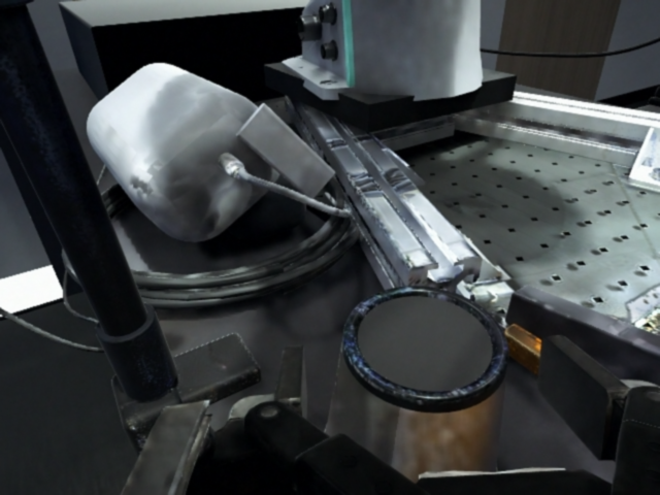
[INFO] greater camera distance (the white rounded box at pixel (163, 122), the point at (595, 163)): the point at (595, 163)
[INFO] the point at (533, 393) range from camera: 21.4 centimeters
[INFO] the point at (93, 341) distance from lens: 136.0 centimeters
[INFO] sensor-to-point at (257, 312) distance: 26.8 centimeters
